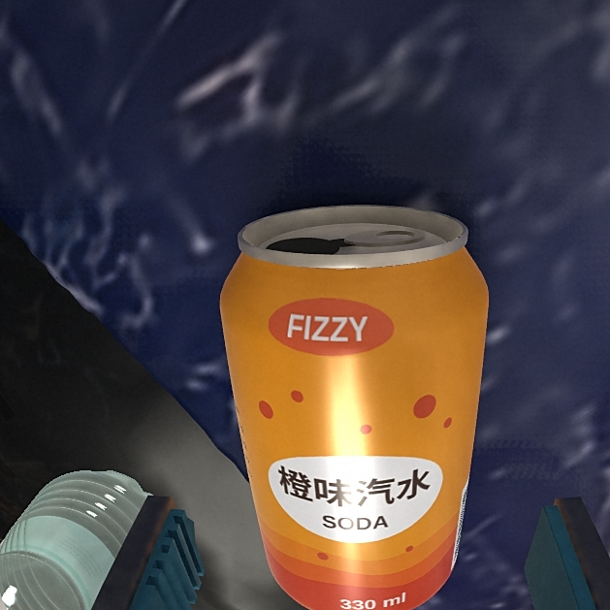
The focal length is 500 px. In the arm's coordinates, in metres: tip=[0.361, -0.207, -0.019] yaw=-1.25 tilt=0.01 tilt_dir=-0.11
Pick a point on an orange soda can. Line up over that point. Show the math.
Orange soda can: at (383, 497)
Where the gripper would land: (363, 504)
Offset right in the image ≈ 0.005 m
Offset up in the image ≈ 0.002 m
Image right, in the arm's axes = (cos(yaw), sin(yaw)) = (cos(-1.25), sin(-1.25)) = (0.315, -0.949)
Image up, in the arm's axes = (-sin(yaw), cos(yaw)) = (0.949, 0.315)
Move = offset right × image right + offset up × image up = 0.005 × (0.315, -0.949) + 0.002 × (0.949, 0.315) = (0.003, -0.004) m
New position = tip + move = (0.361, -0.207) + (0.003, -0.004) = (0.364, -0.211) m
Length of the move = √(0.003² + (-0.004)²) = 0.005 m
Already lined up (within 0.02 m)? 0.005 < 0.02, so yes
